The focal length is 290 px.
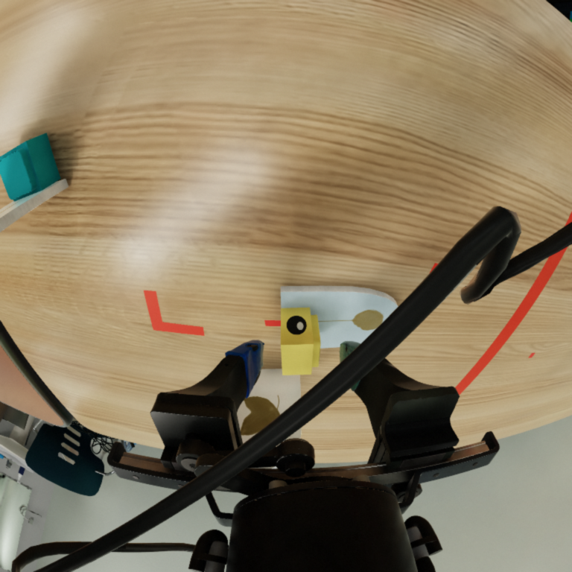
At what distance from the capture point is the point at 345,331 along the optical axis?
0.206 m

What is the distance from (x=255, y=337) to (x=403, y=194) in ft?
0.478

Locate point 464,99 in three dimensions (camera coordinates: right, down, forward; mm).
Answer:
(93, -98, 110)

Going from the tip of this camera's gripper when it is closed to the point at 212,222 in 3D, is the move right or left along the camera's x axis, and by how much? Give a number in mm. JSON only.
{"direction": "left", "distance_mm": 51}

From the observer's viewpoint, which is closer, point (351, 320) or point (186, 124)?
point (186, 124)

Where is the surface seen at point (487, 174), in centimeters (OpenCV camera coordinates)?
(12.0, -6.6, 13.5)

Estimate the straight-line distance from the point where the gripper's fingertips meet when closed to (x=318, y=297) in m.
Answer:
0.031

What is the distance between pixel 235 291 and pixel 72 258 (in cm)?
12.6

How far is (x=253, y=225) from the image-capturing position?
16.1 cm

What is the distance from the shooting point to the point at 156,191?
14.6 centimetres

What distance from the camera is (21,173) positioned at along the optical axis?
106mm

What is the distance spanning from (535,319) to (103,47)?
0.394 m

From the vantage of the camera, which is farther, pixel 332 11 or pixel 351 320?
pixel 351 320

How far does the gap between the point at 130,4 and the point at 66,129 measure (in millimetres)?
78

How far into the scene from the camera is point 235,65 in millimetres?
107

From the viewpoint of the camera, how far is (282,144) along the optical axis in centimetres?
13.2

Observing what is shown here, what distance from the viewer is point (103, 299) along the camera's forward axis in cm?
19.7

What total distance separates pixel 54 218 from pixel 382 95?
213 millimetres

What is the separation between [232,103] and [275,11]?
0.168 ft

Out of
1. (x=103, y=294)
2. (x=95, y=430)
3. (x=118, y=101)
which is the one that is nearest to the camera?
(x=118, y=101)

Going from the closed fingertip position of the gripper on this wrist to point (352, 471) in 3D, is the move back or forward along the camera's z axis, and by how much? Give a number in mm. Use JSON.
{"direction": "back", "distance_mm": 89}

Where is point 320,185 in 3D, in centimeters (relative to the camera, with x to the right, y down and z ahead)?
(1.8, -5.3, 14.6)

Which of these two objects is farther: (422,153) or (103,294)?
(103,294)

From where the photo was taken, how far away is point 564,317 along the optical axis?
21.6 cm

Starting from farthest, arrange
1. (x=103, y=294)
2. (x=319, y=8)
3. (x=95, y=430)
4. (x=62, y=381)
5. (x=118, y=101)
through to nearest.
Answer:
(x=95, y=430)
(x=62, y=381)
(x=103, y=294)
(x=118, y=101)
(x=319, y=8)

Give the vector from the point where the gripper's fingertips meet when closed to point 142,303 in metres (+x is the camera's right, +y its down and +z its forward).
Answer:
(-0.116, -0.023, 0.017)

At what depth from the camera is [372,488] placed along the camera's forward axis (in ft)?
0.225
